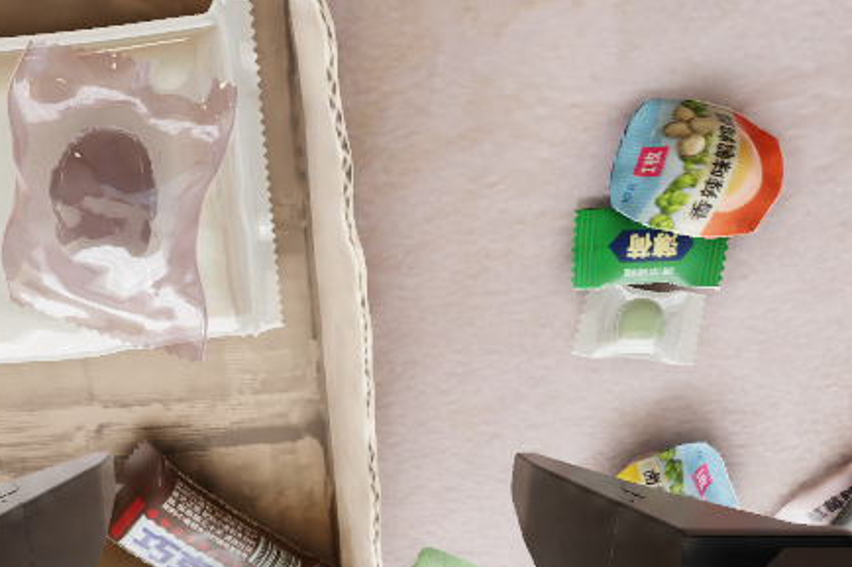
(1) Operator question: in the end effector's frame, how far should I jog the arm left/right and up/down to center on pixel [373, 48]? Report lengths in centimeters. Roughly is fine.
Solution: right by 2 centimeters, up by 7 centimeters
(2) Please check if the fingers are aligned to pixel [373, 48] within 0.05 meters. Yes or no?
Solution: no
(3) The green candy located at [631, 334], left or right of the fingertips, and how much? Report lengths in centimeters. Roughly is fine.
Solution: right by 10 centimeters
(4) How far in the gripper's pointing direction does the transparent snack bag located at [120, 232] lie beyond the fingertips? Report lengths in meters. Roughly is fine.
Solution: about 0.05 meters
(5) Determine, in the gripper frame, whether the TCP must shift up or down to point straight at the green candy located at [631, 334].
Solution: down
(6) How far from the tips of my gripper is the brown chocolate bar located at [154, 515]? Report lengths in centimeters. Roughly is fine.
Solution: about 13 centimeters
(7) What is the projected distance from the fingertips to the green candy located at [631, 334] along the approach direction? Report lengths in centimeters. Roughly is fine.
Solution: about 10 centimeters
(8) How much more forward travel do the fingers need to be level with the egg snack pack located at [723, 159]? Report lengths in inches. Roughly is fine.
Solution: about 4 inches
